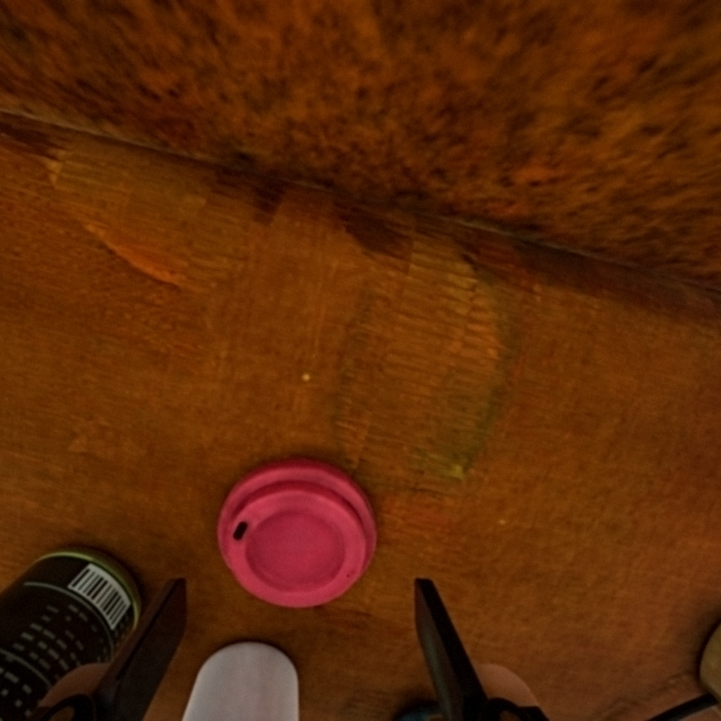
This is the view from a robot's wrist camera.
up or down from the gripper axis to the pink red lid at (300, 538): down
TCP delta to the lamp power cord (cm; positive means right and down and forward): +27.8, +15.3, +7.2
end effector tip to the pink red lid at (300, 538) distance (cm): 4.5
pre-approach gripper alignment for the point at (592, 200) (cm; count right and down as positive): +13.9, -16.7
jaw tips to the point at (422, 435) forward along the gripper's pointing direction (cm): 5.0
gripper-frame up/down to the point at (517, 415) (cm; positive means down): -5.6
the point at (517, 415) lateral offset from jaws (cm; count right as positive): +12.6
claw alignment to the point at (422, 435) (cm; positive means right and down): +6.9, -4.5
